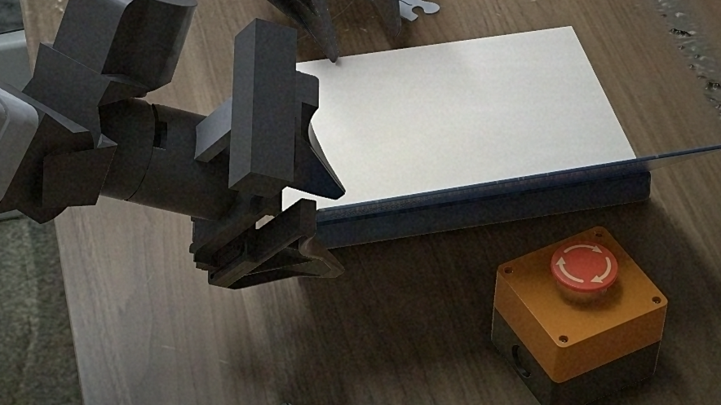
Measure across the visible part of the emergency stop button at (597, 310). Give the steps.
Physical size ≈ 10.4 cm
Opposite edges: (500, 352), (655, 286)
Size in the image = sqrt((655 - 500)^2 + (352 - 286)^2) = 168 px
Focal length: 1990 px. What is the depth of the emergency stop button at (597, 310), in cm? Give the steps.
Depth = focal length * physical size / size in the image = 1990 * 10.4 / 168 = 123.2 cm
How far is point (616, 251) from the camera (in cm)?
118.2
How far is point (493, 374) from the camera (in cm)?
119.5
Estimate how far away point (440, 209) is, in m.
1.266
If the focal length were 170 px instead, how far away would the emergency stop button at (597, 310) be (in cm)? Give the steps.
Depth = focal length * physical size / size in the image = 170 * 10.4 / 168 = 10.5 cm
